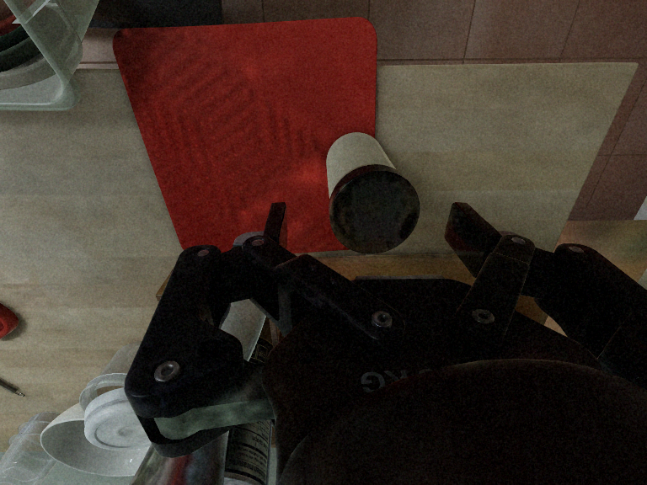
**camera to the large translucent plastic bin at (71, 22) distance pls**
Somewhere near 20.5 cm.

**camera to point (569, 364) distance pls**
Somewhere near 4.4 cm.

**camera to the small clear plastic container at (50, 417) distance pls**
Somewhere near 42.7 cm.

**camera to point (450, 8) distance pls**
Somewhere near 93.5 cm.

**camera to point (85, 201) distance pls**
Somewhere near 27.5 cm.

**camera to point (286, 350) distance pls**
Somewhere near 7.4 cm.

